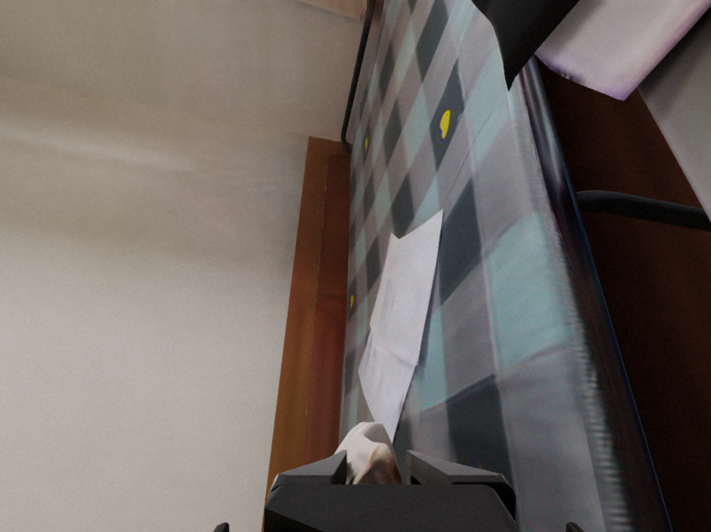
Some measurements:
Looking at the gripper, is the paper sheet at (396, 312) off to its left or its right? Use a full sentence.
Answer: Compared with the jaws, the paper sheet at (396, 312) is off to the right.
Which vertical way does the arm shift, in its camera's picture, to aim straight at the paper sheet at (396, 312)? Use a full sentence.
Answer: Aiming the end effector at the paper sheet at (396, 312) requires, in the camera image, a move up.
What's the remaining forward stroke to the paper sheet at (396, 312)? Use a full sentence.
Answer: Looking down the gripper's axis, the fingertips are behind the paper sheet at (396, 312) by 41.3 cm.
